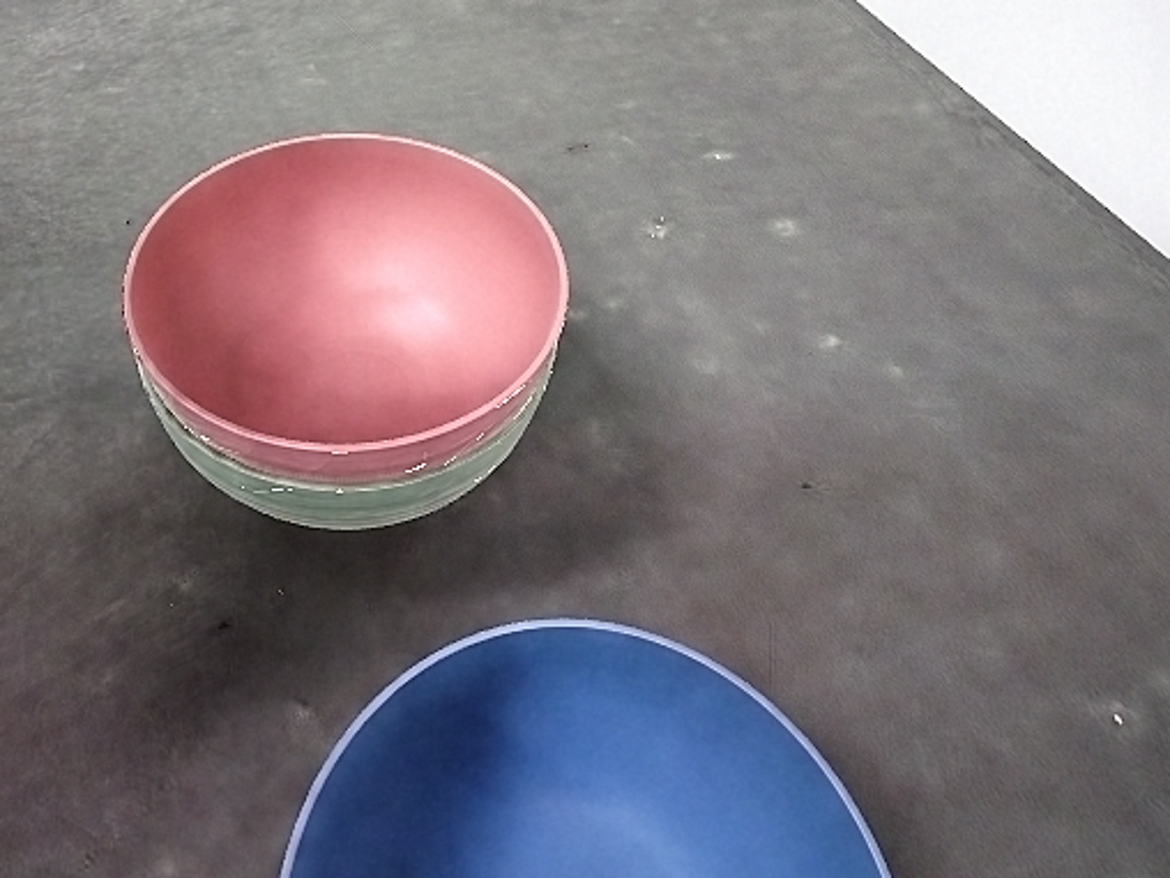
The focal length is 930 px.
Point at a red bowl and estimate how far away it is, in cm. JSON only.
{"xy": [418, 284], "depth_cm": 38.4}
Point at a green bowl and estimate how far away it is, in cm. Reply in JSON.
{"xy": [219, 468], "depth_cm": 28.7}
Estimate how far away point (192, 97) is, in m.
0.52
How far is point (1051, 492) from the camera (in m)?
0.39
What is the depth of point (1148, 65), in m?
0.50
